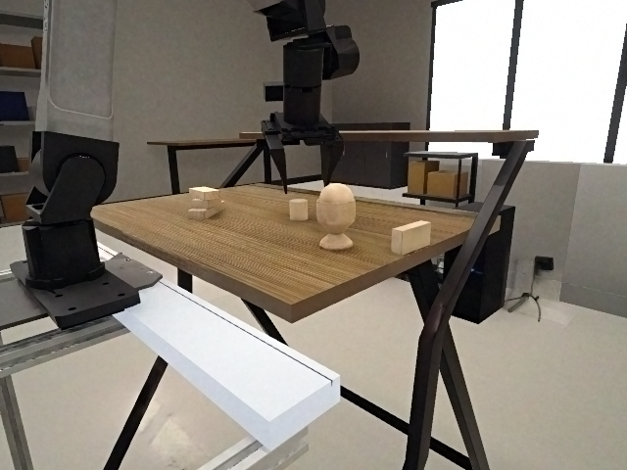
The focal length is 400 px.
The actual distance between the wooden egg cup @ (x=343, y=212) and the wooden block @ (x=420, y=238) is close to 100 millimeters.
Looking through the camera, the wooden egg cup @ (x=343, y=212) is about 472 millimeters away.
The distance separating the point at (x=13, y=363) and the point at (x=12, y=346) is roughly 15 millimeters.
In the real scene, the point at (x=293, y=120) and the point at (x=455, y=385) are separated by 486 millimeters, point to point.
The wooden block @ (x=420, y=238) appears at a camera distance of 485 millimeters.
